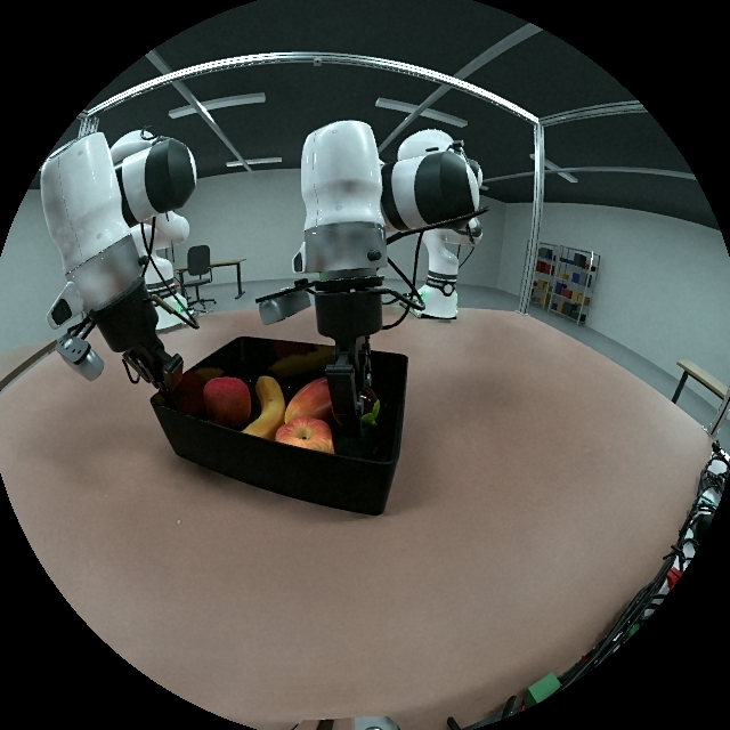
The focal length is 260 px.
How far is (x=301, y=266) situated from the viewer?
28.6 cm

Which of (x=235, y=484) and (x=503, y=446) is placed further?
(x=503, y=446)

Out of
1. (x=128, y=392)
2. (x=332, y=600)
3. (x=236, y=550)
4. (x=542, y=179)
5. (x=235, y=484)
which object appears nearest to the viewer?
(x=332, y=600)

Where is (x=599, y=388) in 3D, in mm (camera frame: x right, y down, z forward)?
(678, 68, 542)

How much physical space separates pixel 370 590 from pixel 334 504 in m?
0.104

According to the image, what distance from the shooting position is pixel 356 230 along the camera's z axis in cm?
22.2

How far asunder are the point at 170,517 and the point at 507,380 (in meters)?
0.685

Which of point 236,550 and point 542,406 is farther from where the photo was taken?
point 542,406

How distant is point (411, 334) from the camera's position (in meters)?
0.799

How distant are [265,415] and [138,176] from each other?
1.161 ft

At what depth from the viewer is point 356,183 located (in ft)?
0.676

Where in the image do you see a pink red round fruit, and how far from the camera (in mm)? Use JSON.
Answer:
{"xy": [225, 391], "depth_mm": 340}

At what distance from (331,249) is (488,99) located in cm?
141.1

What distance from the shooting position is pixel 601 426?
0.394m

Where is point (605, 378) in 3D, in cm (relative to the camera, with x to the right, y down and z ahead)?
(78.7, 4.3, 60.4)

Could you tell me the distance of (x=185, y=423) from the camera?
0.250 m

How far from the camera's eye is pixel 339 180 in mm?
202

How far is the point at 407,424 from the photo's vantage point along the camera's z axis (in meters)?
0.413
